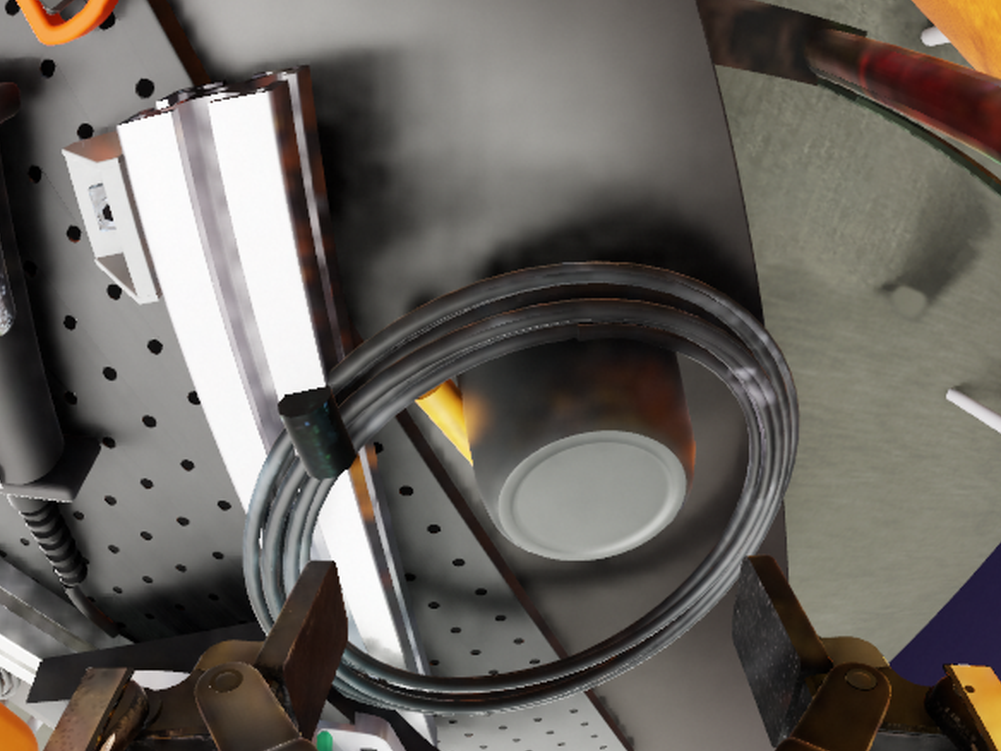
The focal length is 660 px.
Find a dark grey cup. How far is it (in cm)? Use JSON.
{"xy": [576, 487], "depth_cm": 18.7}
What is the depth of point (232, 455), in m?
0.182
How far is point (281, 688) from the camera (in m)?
0.100
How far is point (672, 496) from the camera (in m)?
0.191
